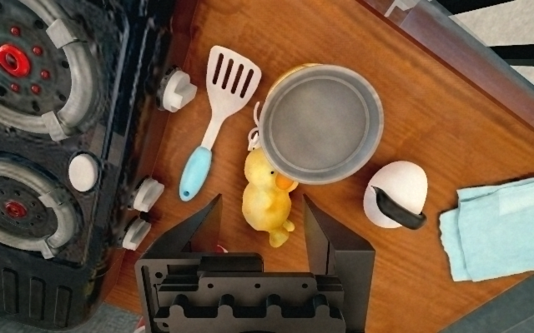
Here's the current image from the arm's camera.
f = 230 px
Query: From the wrist cam's point of view, where is the surface at [251, 233] relative to the gripper's aim, horizontally and vertically?
[A] 11 mm to the left; 47 mm down
[B] 11 mm to the left; 47 mm up
Result: A
Query: Horizontal and vertical move so the jaws point at the surface at [236, 153]?
[A] 21 mm to the left; 38 mm up
[B] 21 mm to the right; 38 mm down
[C] 21 mm to the left; 38 mm down
[D] 21 mm to the right; 38 mm up
Result: A
Query: Approach-axis distance from fingertips to the surface at [251, 233], please.
[A] 25 mm
[B] 12 mm
Result: A
